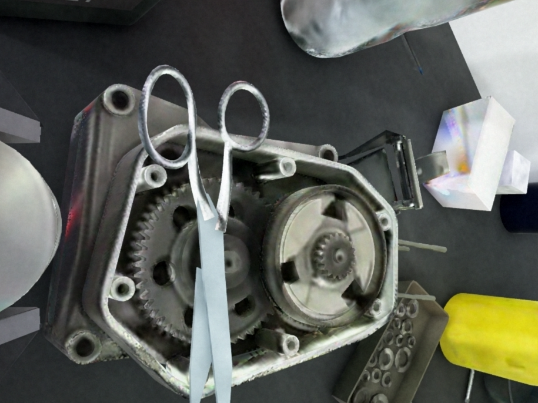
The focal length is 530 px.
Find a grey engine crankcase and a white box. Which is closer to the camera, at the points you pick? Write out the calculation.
Grey engine crankcase: at (302, 235), depth ≈ 30.0 cm
White box: at (481, 126), depth ≈ 55.1 cm
Comparison: 30.0 < 55.1
Closer to the camera: grey engine crankcase
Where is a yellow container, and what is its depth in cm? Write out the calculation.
Position in the image: (506, 347)
Edge pixels: (505, 378), (515, 299)
Size in the image = sqrt((515 - 505)^2 + (378 - 299)^2) = 80 px
True size ≈ 8.1 cm
Distance from the camera = focal length * true size / size in the image = 530 * 8.1 / 80 = 53.7 cm
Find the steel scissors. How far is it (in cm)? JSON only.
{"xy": [210, 302], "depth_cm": 25.8}
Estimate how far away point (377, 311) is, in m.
0.325
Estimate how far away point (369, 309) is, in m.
0.322
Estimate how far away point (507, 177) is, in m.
0.578
